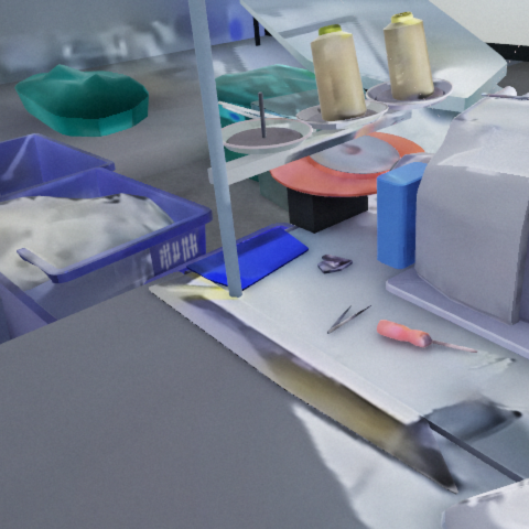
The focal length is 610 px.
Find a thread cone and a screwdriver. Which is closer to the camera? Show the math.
Thread cone: pixel (333, 83), depth ≈ 83.8 cm
Screwdriver: pixel (395, 328), depth ≈ 70.5 cm
Comparison: 70.5 < 83.8
Answer: screwdriver
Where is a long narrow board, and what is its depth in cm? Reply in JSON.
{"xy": [301, 370], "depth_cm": 67.3}
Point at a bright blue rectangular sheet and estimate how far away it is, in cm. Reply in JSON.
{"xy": [254, 266], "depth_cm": 89.2}
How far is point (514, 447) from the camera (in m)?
0.556
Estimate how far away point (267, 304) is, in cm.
80.2
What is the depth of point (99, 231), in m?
1.792
